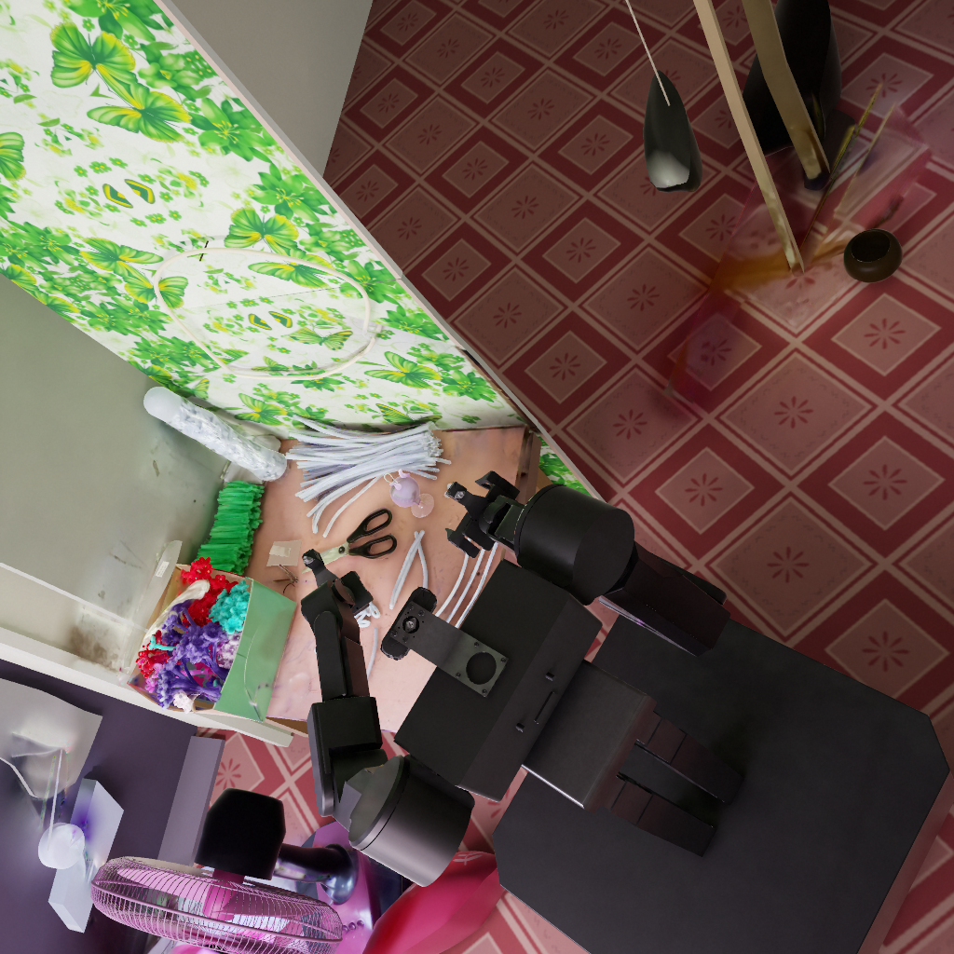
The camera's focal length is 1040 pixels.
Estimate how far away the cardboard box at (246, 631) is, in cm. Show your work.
Physical size ≈ 24.9 cm
Opposite edges: (234, 717), (254, 580)
Apparent size = √((254 - 234)² + (717 - 580)²) = 138 px
Depth = focal length · physical size / apparent size = 1040 · 24.9 / 138 = 187.7 cm
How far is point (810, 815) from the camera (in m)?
1.646
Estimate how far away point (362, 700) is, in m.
1.636
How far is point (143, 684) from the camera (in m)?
1.988
